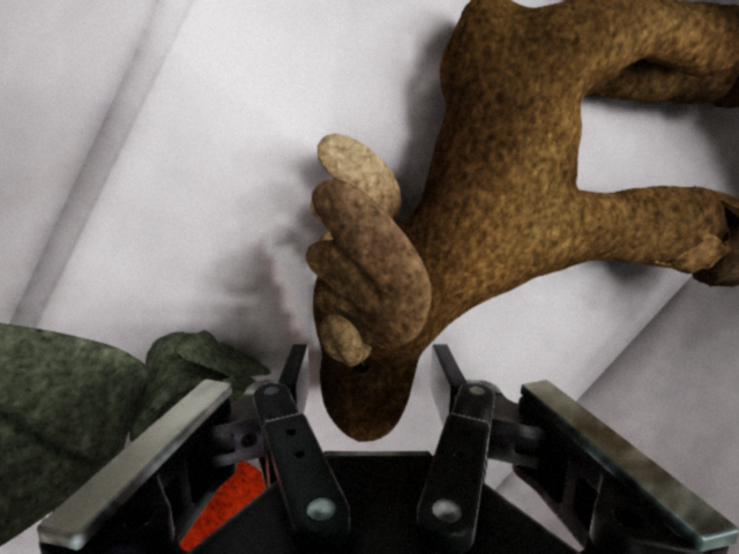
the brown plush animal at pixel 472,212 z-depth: 137 millimetres
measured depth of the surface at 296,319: 201 millimetres
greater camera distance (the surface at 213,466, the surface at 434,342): the surface at 434,342
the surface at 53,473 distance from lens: 140 millimetres
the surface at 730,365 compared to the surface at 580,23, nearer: the surface at 580,23
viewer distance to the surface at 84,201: 185 millimetres
